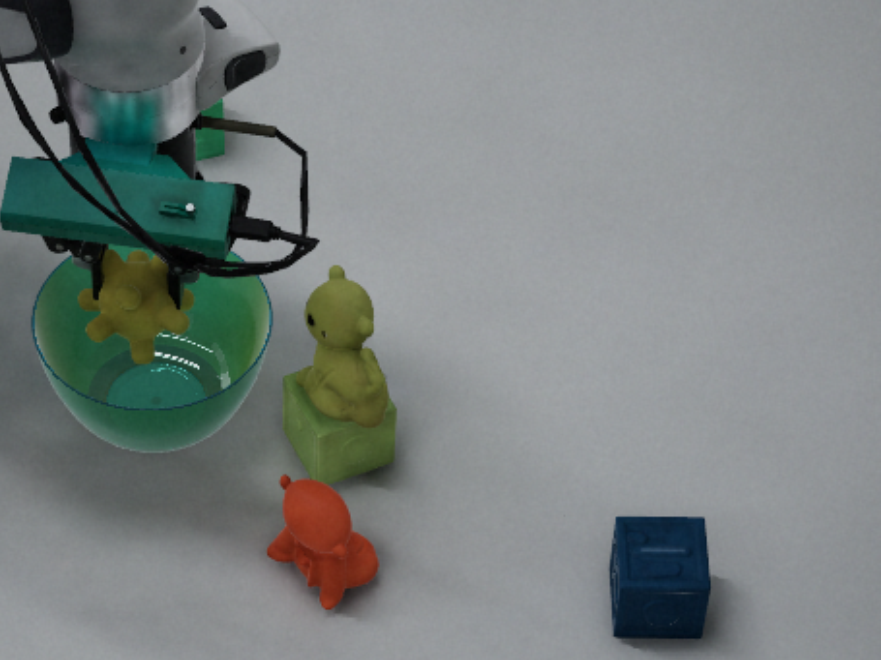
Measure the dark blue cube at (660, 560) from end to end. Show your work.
Physical size ≈ 7.4 cm
Edges: (660, 517), (660, 638)
Size in pixels = 638 - 517 = 121 px
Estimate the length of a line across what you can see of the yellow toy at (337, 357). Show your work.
Physical size ≈ 8.8 cm
Edges: (323, 282), (349, 421)
Size in pixels = sqrt((349 - 323)^2 + (421 - 282)^2) = 141 px
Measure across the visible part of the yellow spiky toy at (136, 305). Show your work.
Physical size ≈ 5.8 cm
Edges: (103, 285), (181, 333)
Size in pixels = sqrt((181 - 103)^2 + (333 - 285)^2) = 92 px
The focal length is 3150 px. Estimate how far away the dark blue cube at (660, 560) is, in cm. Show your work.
Distance from the camera = focal length * physical size / size in pixels = 3150 * 7.4 / 121 = 192.6 cm
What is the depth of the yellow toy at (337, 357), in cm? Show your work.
Distance from the camera = focal length * physical size / size in pixels = 3150 * 8.8 / 141 = 196.6 cm
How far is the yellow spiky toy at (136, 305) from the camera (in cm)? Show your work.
Distance from the camera = focal length * physical size / size in pixels = 3150 * 5.8 / 92 = 198.6 cm
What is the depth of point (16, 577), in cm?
194.9
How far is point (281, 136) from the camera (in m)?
1.832
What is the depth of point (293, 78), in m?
2.224
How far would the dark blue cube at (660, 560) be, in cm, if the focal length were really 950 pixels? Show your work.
Distance from the camera = focal length * physical size / size in pixels = 950 * 7.4 / 121 = 58.1 cm
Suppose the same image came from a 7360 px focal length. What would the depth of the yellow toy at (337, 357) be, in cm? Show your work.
Distance from the camera = focal length * physical size / size in pixels = 7360 * 8.8 / 141 = 459.3 cm
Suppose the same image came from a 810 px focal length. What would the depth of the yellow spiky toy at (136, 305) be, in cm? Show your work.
Distance from the camera = focal length * physical size / size in pixels = 810 * 5.8 / 92 = 51.1 cm
